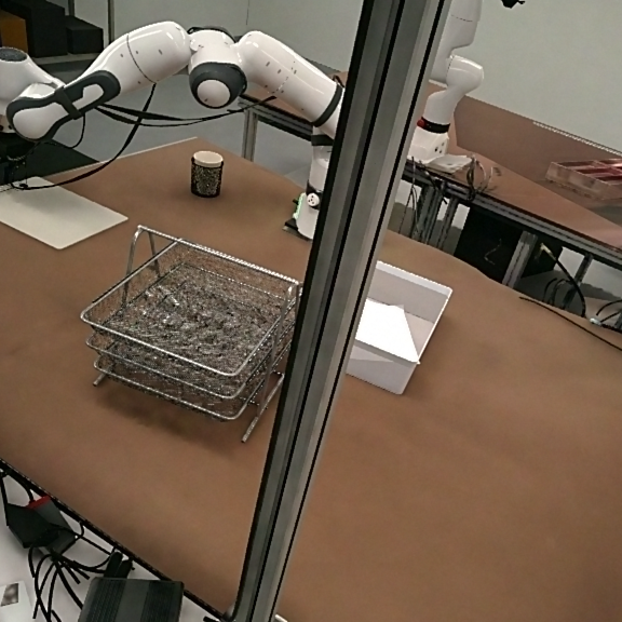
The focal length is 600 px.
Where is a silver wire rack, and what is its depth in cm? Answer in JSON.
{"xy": [153, 348], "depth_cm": 90.9}
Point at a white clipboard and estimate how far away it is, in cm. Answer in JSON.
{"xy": [46, 215], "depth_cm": 146.6}
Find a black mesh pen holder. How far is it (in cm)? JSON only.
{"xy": [203, 174], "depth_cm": 168.6}
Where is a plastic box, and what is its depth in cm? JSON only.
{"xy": [374, 364], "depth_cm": 120.4}
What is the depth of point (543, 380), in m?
1.390
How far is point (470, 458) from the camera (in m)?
1.136
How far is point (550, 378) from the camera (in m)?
1.403
